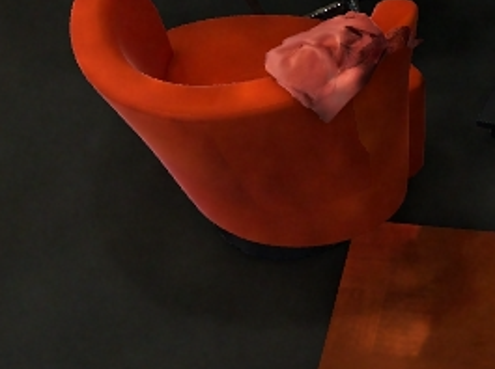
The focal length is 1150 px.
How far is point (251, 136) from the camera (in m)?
2.689
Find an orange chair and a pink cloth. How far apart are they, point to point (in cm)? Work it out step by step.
Orange chair: at (191, 107), depth: about 265.5 cm
Pink cloth: at (309, 66), depth: about 256.4 cm
Offset in the image plane: about 27.7 cm
Depth offset = 265.5 - 256.4 = 9.1 cm
Distance = sqrt(offset in the image plane^2 + depth offset^2) = sqrt(27.7^2 + 9.1^2) = 29.2 cm
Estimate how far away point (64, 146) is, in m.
3.791
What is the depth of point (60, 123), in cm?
386.1
